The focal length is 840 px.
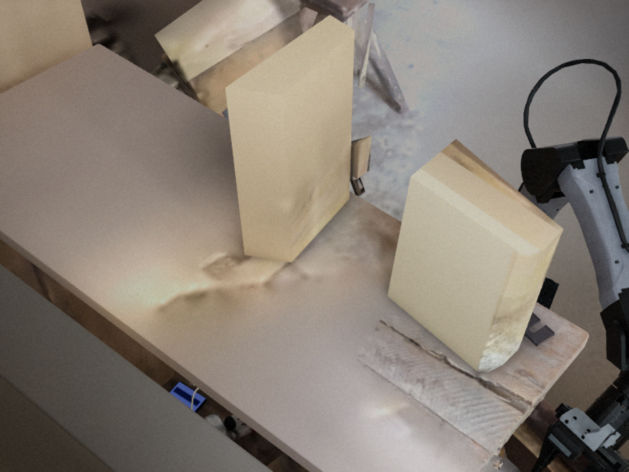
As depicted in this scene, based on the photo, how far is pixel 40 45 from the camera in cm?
126.9

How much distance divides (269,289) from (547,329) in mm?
320

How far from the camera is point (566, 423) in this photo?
3.138ft

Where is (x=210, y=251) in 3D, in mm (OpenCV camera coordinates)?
(-128, 19, 1031)

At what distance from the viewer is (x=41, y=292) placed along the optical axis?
1.56 meters

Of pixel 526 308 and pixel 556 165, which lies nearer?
pixel 526 308

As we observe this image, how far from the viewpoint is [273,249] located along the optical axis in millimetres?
1005

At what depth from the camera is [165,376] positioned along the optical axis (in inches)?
80.97

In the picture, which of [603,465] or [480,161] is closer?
[480,161]

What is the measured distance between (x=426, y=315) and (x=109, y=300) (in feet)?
1.20

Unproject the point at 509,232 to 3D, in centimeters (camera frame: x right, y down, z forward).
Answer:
(18.0, -0.3, 78.2)

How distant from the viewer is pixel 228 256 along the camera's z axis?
1025 millimetres

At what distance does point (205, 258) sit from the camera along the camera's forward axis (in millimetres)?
1024

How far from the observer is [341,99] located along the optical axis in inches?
36.71

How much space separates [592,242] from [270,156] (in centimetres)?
42.2

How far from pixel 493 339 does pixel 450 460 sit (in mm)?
131

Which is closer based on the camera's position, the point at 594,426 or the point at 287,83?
the point at 287,83
